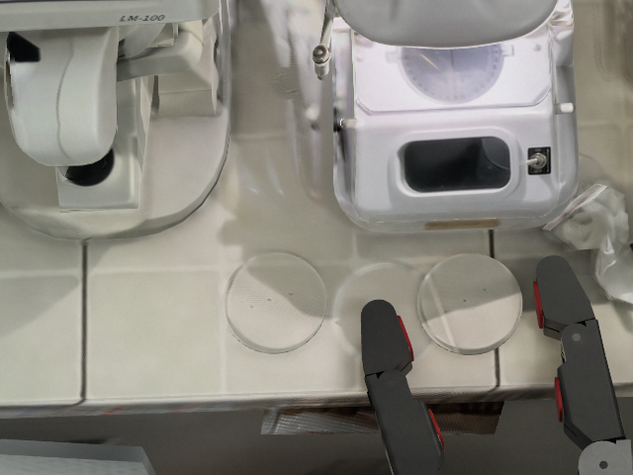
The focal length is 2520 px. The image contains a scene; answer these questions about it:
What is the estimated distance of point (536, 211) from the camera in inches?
70.54

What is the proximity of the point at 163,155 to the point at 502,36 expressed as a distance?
0.31 meters

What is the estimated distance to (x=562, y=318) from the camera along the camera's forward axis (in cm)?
178.5

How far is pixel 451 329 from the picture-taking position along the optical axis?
183.9 centimetres

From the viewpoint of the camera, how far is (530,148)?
1.76 m

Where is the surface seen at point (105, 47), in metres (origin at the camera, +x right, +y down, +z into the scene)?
(-0.136, -0.122, 1.623)

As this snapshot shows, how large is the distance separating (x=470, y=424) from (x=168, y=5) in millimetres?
469

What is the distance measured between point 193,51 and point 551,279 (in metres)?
0.30

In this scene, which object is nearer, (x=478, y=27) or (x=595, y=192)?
(x=478, y=27)

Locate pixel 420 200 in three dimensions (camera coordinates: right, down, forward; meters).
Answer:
(0.074, -0.026, 1.787)

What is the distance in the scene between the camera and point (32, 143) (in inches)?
64.26

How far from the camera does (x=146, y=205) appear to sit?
1.85 m

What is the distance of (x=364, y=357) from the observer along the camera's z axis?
5.860ft

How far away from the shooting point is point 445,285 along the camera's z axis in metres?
1.85

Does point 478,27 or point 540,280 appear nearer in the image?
point 478,27

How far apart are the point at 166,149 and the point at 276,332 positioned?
0.16 m

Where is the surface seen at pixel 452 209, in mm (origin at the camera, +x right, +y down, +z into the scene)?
(97, -20, 1792)

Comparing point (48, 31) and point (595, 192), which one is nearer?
point (48, 31)

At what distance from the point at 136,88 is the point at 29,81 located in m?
0.17

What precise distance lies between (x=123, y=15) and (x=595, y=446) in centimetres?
45.4

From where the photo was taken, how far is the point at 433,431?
5.776ft
